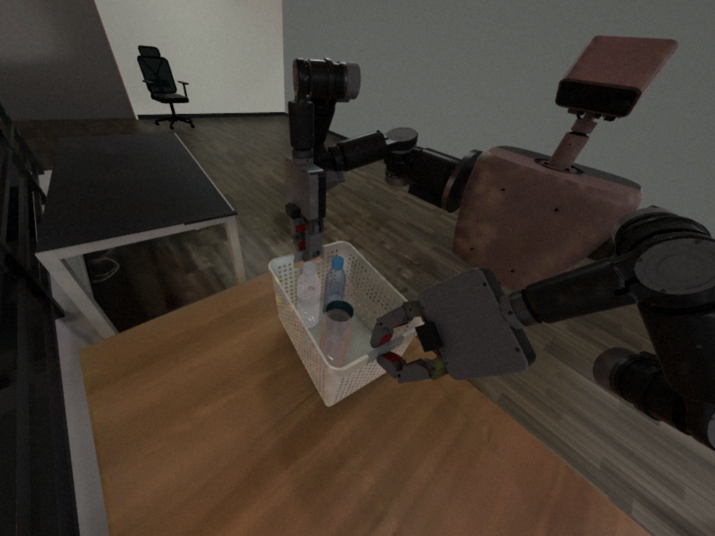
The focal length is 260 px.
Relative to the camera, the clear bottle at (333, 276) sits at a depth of 27.2 in.
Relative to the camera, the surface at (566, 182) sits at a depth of 19.7 in.
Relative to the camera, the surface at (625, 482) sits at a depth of 52.6 in.
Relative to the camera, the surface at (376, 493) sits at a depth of 21.1 in.
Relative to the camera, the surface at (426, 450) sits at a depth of 24.2 in.
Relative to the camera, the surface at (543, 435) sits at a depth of 56.5 in.
